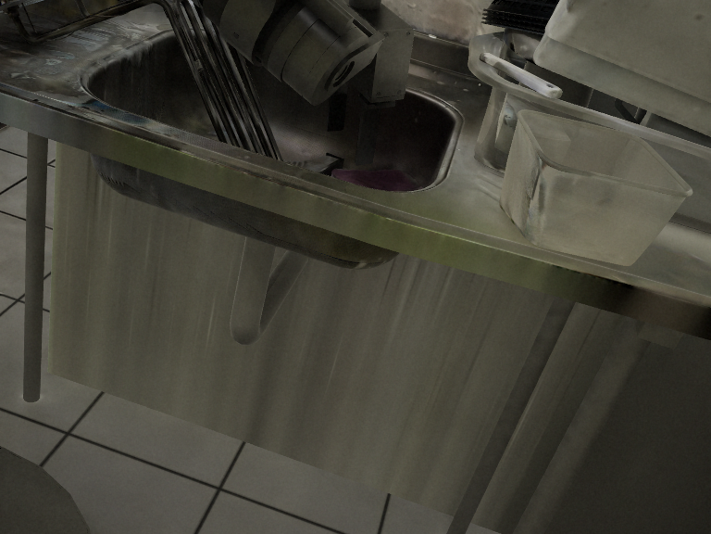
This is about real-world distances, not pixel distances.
Measure the straight-line distance from point (255, 19) to point (553, 315). Tell me briefly.
Answer:
The Euclidean distance from point (255, 19) to point (553, 315) measures 779 mm.
Work out how far the metal heating element located at (193, 62) is from the white handled utensil located at (542, 85). Use a full sentence.
Answer:
The metal heating element located at (193, 62) and the white handled utensil located at (542, 85) are 370 mm apart.
I want to know how far the white handled utensil located at (542, 85) is from the camera. Use a full sentence.
Answer:
The range from the camera to the white handled utensil located at (542, 85) is 778 mm.
I need to know: is the translucent plastic box located at (563, 171) nearer the camera than the translucent plastic tub located at (607, 81) is?
Answer:
yes
What's the z-distance of point (503, 269) from the camera? Tell me briefly.
Answer:
The range from the camera to point (503, 269) is 676 mm.
Between the metal heating element located at (193, 62) and point (231, 38), which is nearer the lens? Use a full sentence.
Answer:
When point (231, 38) and the metal heating element located at (193, 62) are compared by distance to the camera, the closer is point (231, 38).
What distance is point (361, 43) from the camera at? Tell me briefly.
Answer:
The distance between the lens and point (361, 43) is 563 mm.
Tell me the distance from the viewpoint to point (255, 19). Tell me briefly.
Answer:
In camera coordinates, point (255, 19) has a depth of 540 mm.
